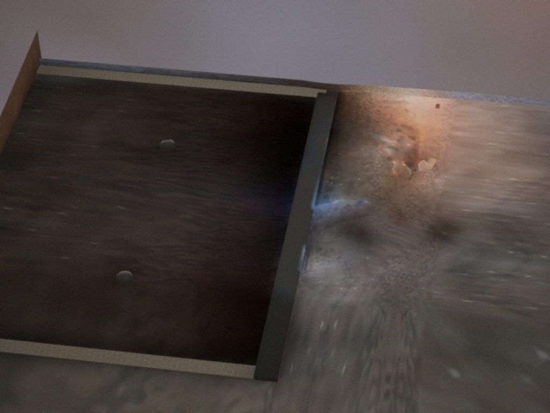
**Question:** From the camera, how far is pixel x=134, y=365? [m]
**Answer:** 3.65 metres

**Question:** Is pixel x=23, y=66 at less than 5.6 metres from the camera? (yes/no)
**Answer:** yes

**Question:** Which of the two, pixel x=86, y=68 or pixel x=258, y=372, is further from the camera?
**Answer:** pixel x=86, y=68

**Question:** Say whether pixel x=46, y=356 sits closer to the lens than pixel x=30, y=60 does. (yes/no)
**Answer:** yes

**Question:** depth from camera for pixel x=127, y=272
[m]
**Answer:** 3.87 metres

